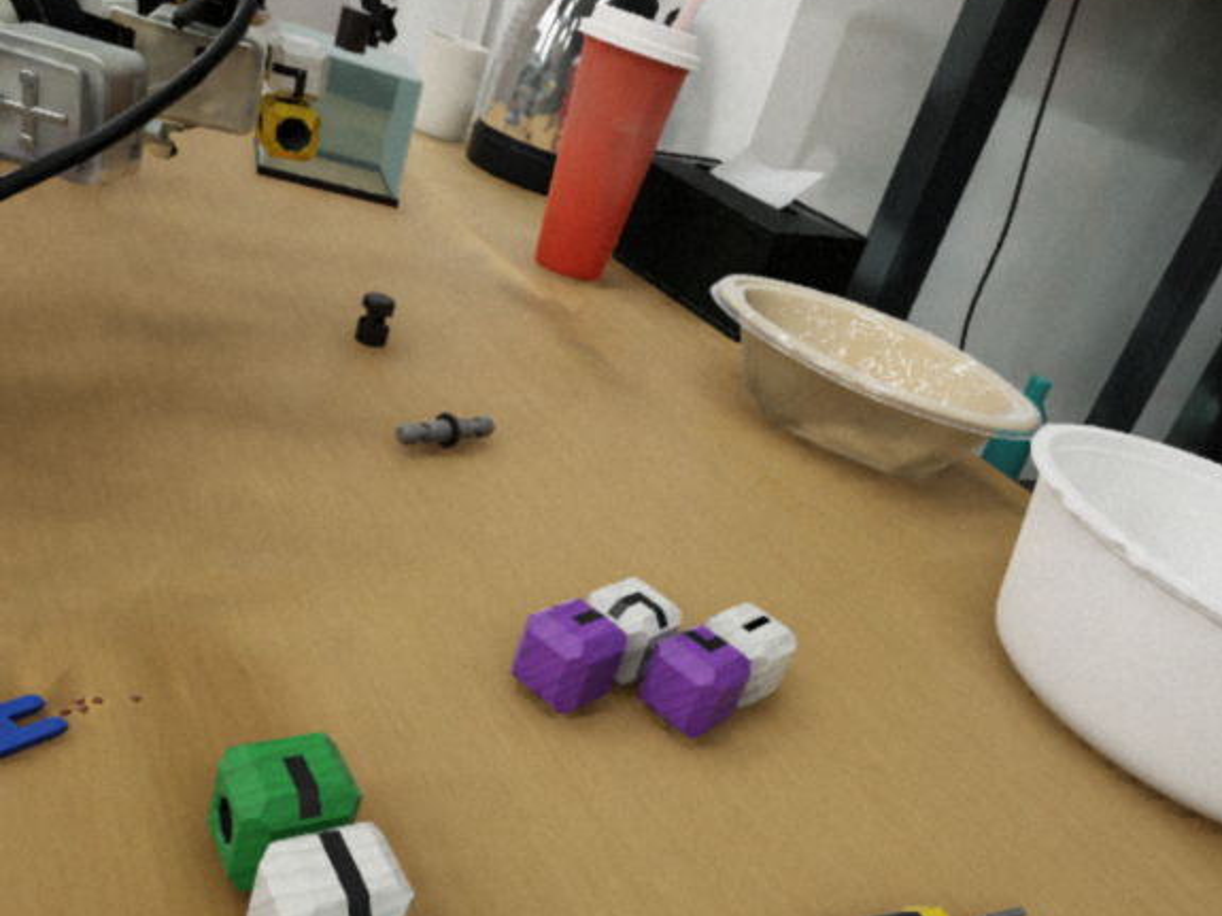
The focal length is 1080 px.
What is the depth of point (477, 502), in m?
0.467
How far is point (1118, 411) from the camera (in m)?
1.416
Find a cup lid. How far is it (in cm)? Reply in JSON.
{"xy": [632, 39], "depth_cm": 74.0}
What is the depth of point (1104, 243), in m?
1.365
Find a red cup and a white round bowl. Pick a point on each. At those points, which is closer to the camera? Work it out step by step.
Red cup: pixel (636, 98), depth ~ 76.4 cm
White round bowl: pixel (1159, 596), depth ~ 41.6 cm
Comparison: 41.6 < 76.4
Closer to the camera: white round bowl
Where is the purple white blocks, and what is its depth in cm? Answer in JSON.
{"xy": [596, 645], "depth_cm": 35.0}
